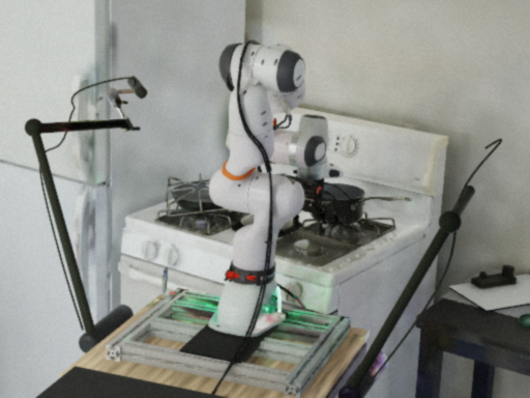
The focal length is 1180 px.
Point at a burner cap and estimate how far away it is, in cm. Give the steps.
Location: (308, 243)
Endpoints: (293, 245), (321, 245)
Apparent size = 321 - 293 = 28 px
Physical size ≈ 8.2 cm
Distance = focal length * physical size / apparent size = 1180 * 8.2 / 28 = 345.6 cm
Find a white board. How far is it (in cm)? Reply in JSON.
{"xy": [490, 293], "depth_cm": 357.9}
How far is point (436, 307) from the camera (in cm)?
348.6
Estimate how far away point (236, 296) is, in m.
3.032
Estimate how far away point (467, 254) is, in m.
3.866
